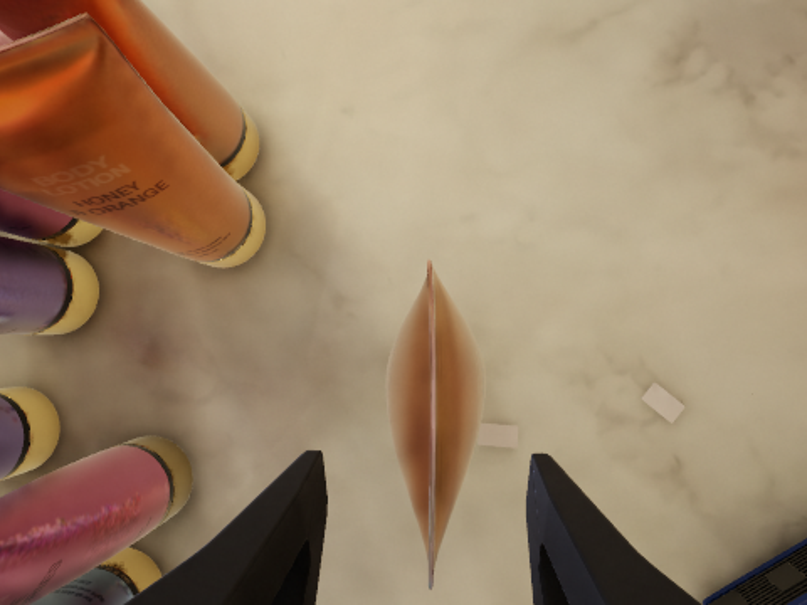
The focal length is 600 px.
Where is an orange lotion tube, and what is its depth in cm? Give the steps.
Position in the image: (437, 394)
Edges: (435, 272), (435, 560)
Size in pixels = 560 − 272 = 288 px
True size ≈ 6.9 cm
Distance = focal length × true size / size in pixels = 600 × 6.9 / 288 = 14.4 cm
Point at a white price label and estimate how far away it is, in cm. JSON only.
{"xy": [503, 439], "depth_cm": 32.9}
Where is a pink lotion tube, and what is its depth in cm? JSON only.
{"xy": [61, 518], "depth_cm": 20.9}
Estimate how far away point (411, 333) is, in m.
0.159
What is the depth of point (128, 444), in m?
0.307
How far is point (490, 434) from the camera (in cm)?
32.9
